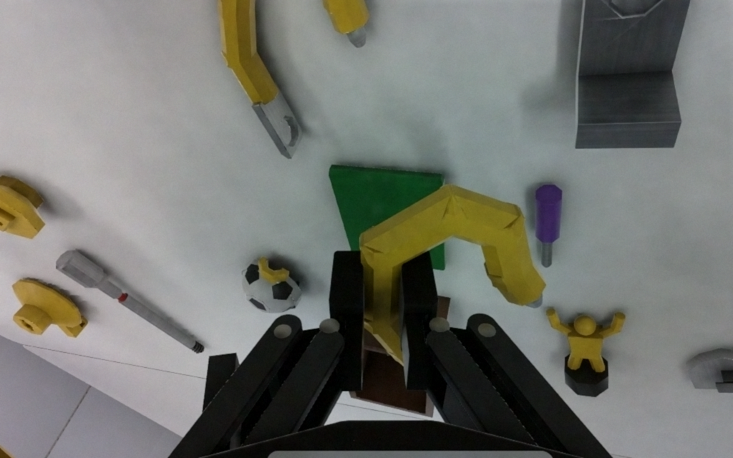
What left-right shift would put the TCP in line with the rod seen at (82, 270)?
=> 9.1 in to the left.
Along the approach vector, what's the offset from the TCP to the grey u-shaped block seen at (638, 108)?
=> Roughly 0.9 in.
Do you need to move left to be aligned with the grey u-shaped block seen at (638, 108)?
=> No
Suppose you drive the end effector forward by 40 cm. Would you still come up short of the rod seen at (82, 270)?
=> No
